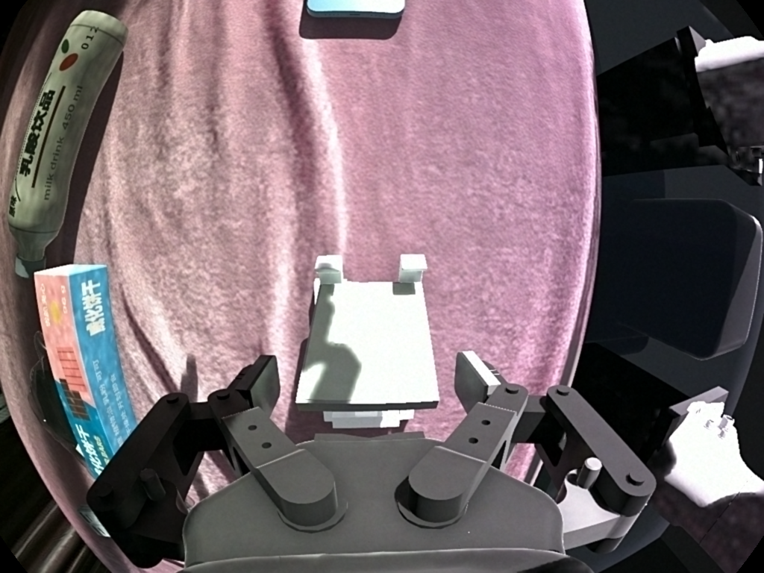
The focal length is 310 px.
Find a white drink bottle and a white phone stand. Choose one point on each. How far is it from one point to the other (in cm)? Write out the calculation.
White drink bottle: pixel (43, 190), depth ~ 13.1 cm
White phone stand: pixel (375, 352), depth ~ 14.6 cm
Gap across the image ~ 27.8 cm
Depth gap = 14.6 - 13.1 = 1.5 cm
Straight-line distance = sqrt(gap across the image**2 + depth gap**2) = sqrt(27.8**2 + 1.5**2) = 27.8 cm
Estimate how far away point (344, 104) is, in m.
0.184
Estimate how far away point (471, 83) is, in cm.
18.3
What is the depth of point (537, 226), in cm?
20.3
